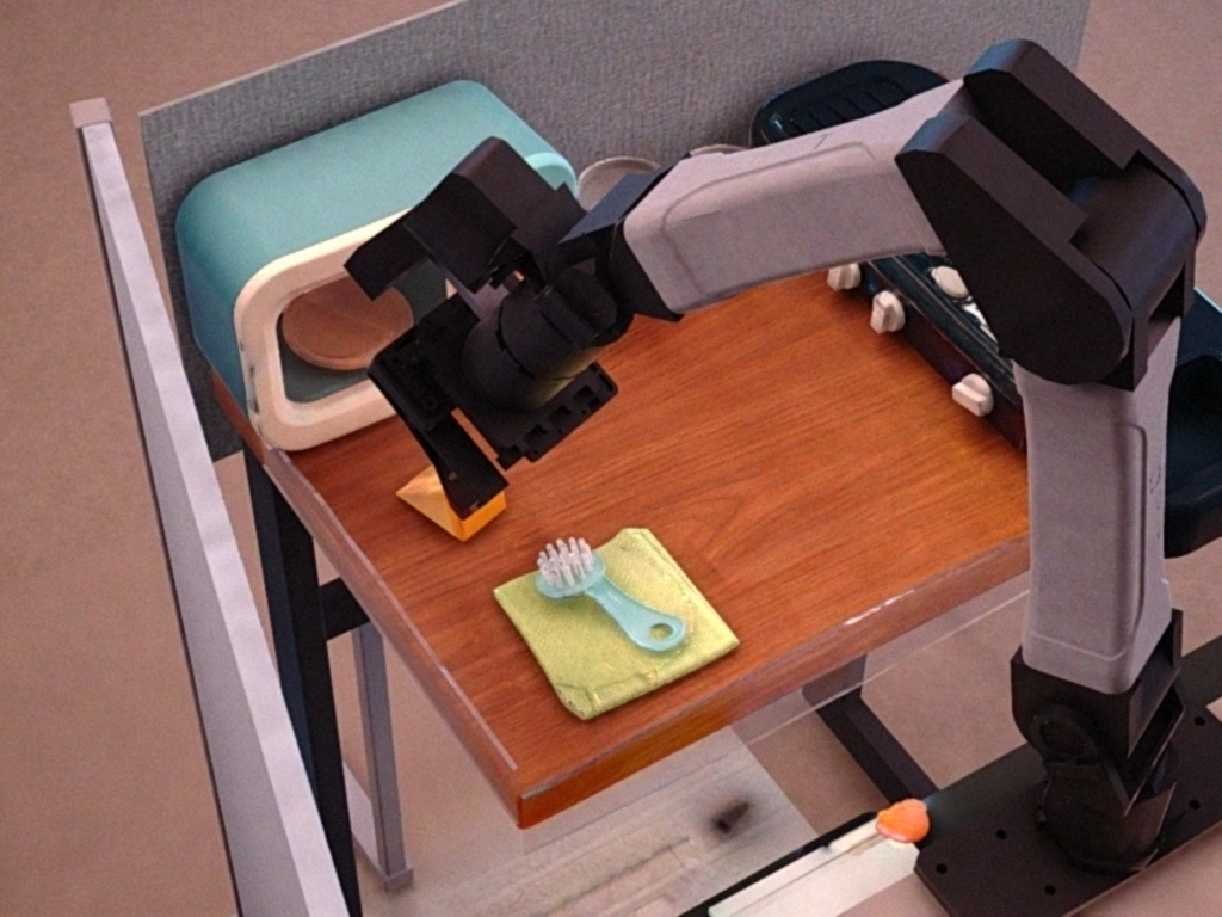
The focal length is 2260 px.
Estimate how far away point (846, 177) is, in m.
0.974
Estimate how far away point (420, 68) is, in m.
1.406
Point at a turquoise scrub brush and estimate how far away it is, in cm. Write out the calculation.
Pixel: (590, 578)
Endpoints: (550, 556), (665, 650)
Apparent size = sqrt((665 - 550)**2 + (650 - 556)**2) = 149 px
Real size ~ 8.7 cm
Depth = focal length * real size / apparent size = 2260 * 8.7 / 149 = 132.0 cm
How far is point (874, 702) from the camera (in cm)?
217.0
